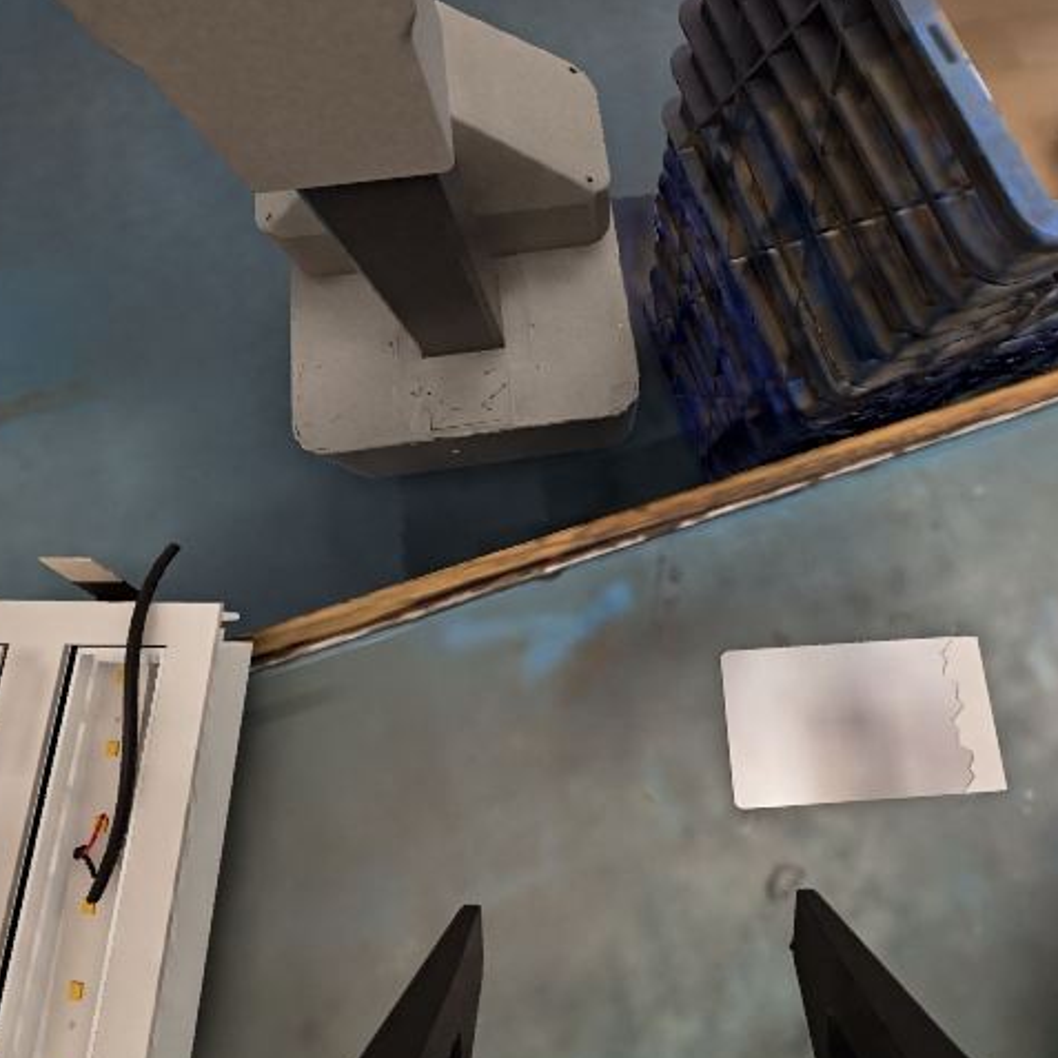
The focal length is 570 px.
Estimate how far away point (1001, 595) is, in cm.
21.0
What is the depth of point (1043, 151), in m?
0.542
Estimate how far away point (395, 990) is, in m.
0.180
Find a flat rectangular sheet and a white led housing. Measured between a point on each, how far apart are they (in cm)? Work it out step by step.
Flat rectangular sheet: at (866, 688), depth ≈ 20.1 cm
White led housing: at (7, 721), depth ≈ 16.2 cm
Offset in the image plane ≈ 26.4 cm
Depth offset = 20.1 - 16.2 = 3.9 cm
Distance = √(offset in the image plane² + depth offset²) = √(26.4² + 3.9²) = 26.7 cm
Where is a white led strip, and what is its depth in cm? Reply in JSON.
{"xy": [67, 994], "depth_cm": 15.4}
